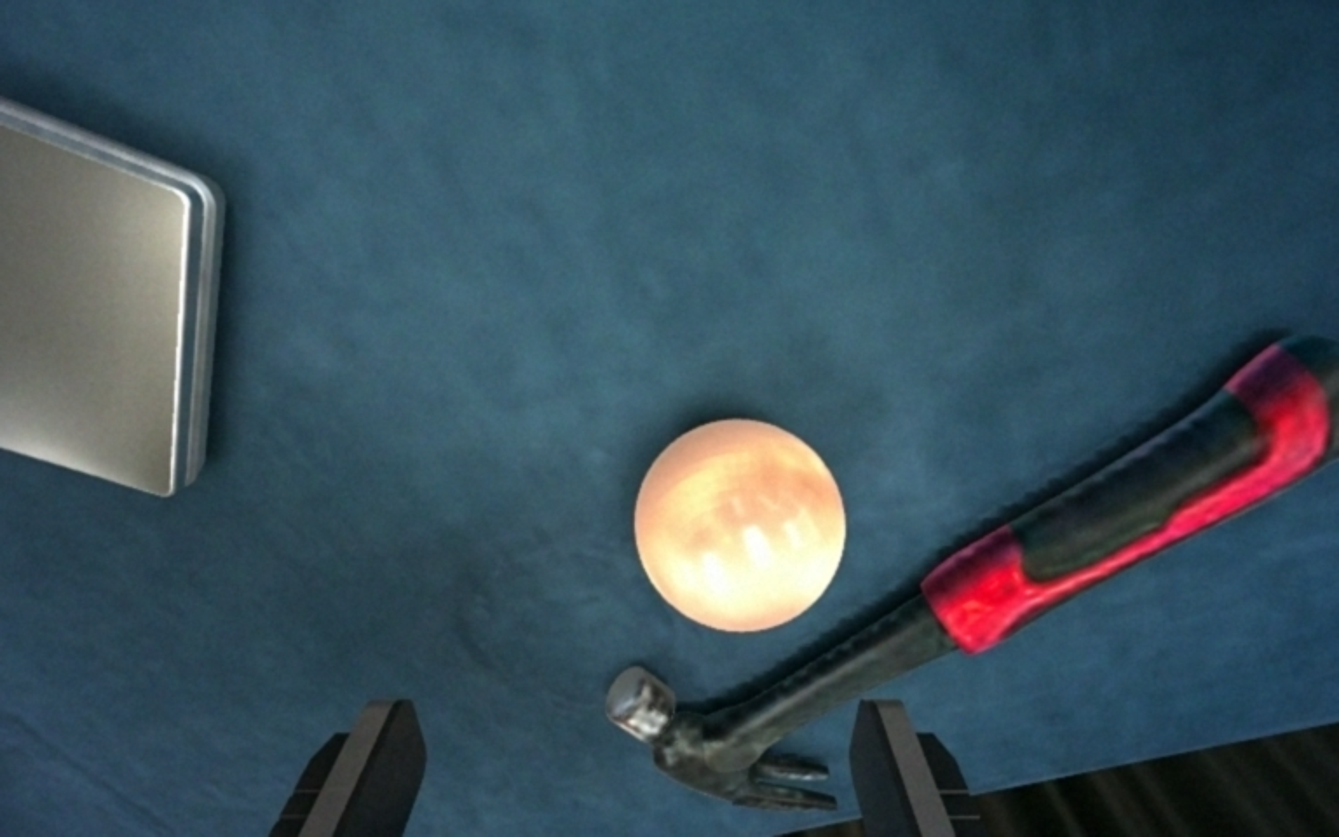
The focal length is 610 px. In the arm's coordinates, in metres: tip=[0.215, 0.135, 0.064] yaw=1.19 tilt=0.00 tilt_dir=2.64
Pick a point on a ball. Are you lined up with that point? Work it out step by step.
Ball: pixel (733, 544)
Spot straight below the gripper: (646, 547)
Offset right in the picture ≈ 0.022 m
Offset up in the picture ≈ 0.010 m
Picture right, in the arm's axes = (cos(yaw), sin(yaw)) = (cos(1.19), sin(1.19)) = (0.372, 0.928)
Picture up, in the arm's axes = (-sin(yaw), cos(yaw)) = (-0.928, 0.372)
Move = offset right · picture right + offset up · picture up = 0.022 · (0.372, 0.928) + 0.010 · (-0.928, 0.372) = (-0.001, 0.024) m
Goal = tip + move = (0.215, 0.135) + (-0.001, 0.024) = (0.214, 0.159) m
Length of the move = √((-0.001)² + 0.024²) = 0.024 m
Lined up (within 0.02 m)? 0.024 ≥ 0.02, so no
